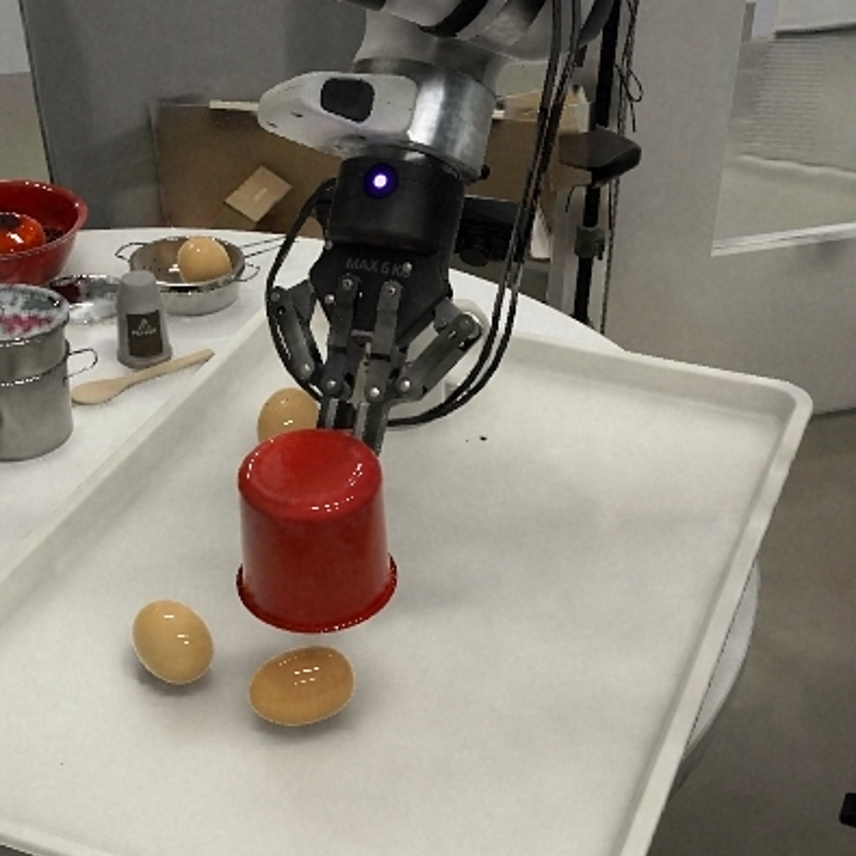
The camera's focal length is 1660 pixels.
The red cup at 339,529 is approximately eight centimetres in width.
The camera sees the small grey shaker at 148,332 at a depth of one hundred thirty-two centimetres.
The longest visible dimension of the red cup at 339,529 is eleven centimetres.
